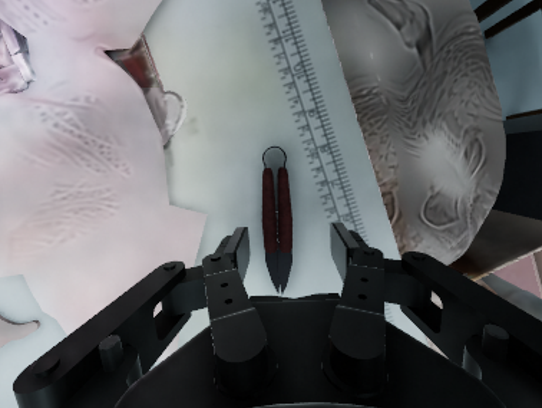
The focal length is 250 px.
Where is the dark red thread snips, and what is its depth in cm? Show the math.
Position in the image: (283, 257)
Endpoints: (260, 220), (292, 220)
Apparent span = 292 - 260 = 32 px
True span ≈ 2.1 cm
Depth = focal length × true span / apparent span = 250 × 2.1 / 32 = 16.4 cm
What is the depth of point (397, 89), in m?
0.279
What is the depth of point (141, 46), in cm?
16.7
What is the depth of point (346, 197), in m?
0.175
